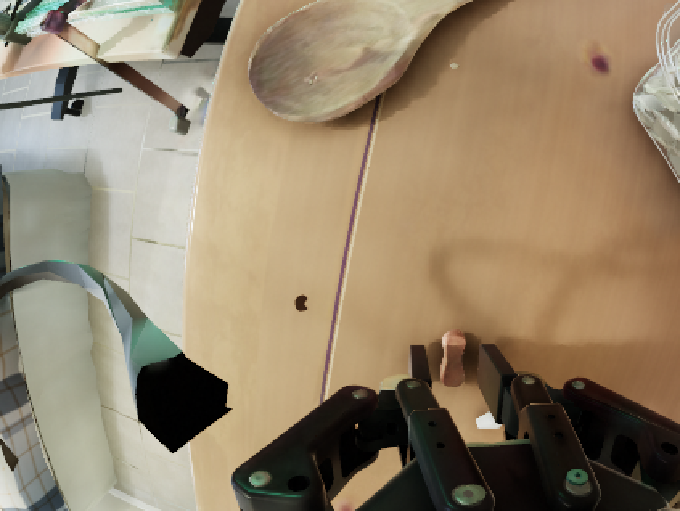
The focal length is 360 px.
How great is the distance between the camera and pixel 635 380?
5.93 inches

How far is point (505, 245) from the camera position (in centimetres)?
15.4

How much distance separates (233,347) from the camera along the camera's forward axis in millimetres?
181

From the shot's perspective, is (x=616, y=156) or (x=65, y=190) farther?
(x=65, y=190)

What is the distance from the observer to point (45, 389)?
99.1 centimetres

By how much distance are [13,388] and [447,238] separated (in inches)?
54.74

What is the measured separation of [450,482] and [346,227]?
0.12m

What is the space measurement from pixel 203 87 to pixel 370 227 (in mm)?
1150

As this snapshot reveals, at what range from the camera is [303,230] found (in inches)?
6.59

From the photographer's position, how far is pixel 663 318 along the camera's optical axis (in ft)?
0.47

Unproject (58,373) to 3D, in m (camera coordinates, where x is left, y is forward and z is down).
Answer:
(1.122, 1.072, 0.404)

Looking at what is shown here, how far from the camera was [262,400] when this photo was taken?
0.601 feet

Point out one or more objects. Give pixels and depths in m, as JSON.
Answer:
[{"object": "wooden spoon", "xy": [299, 85], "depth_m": 0.149}]

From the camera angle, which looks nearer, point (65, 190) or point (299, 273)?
point (299, 273)

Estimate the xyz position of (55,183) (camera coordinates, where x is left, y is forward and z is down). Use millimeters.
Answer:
(1008, 997, -282)

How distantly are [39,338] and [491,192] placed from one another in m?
1.45

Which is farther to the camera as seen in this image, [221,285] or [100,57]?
[100,57]

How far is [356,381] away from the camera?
0.570ft
